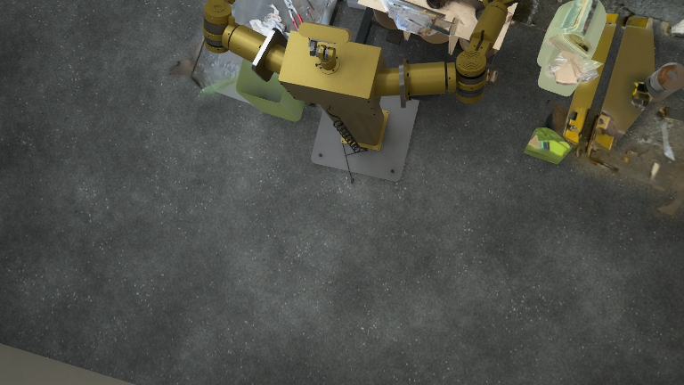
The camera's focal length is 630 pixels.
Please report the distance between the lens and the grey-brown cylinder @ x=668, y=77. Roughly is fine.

9 ft

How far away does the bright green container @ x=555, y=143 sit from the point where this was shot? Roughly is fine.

9 ft

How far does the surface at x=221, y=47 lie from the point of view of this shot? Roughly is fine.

7 ft

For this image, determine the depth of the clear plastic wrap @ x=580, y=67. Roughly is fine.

9 ft

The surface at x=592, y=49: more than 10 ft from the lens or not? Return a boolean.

false

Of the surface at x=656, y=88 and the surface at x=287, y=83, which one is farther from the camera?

the surface at x=656, y=88

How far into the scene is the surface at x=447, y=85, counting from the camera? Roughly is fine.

7 ft

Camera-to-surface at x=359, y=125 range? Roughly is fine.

8 ft

